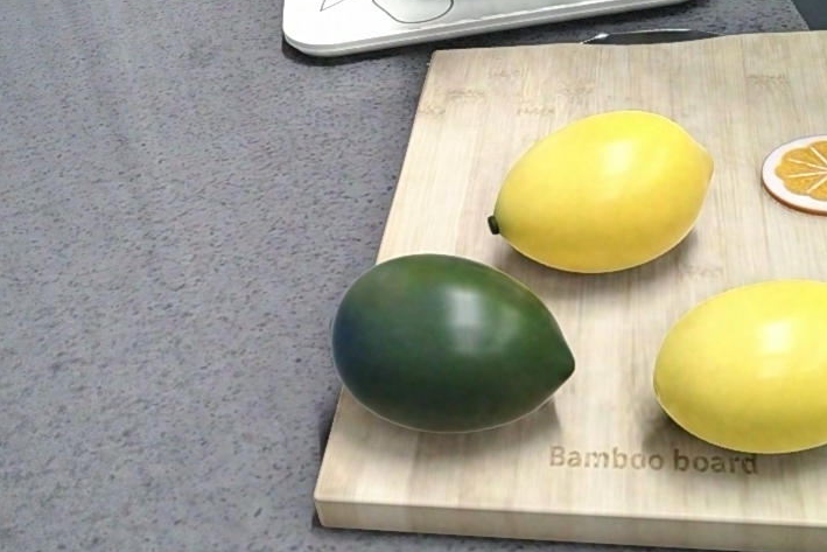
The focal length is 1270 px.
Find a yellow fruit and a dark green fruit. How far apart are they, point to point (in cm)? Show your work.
Yellow fruit: pixel (740, 383), depth ≈ 40.0 cm
Dark green fruit: pixel (448, 355), depth ≈ 42.6 cm
Difference in the image plane ≈ 8.9 cm
Depth difference = 42.6 - 40.0 = 2.6 cm
Distance = √(difference in the image plane² + depth difference²) = √(8.9² + 2.6²) = 9.3 cm
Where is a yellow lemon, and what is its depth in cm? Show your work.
Location: (589, 172)
Edges: (526, 151), (687, 232)
Apparent size = √((687 - 526)² + (232 - 151)²) = 180 px
True size ≈ 7.0 cm
Distance from the camera = focal length × true size / apparent size = 1270 × 7.0 / 180 = 49.4 cm
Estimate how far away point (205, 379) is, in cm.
53.8
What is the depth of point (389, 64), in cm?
73.9
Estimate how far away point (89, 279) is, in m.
0.615
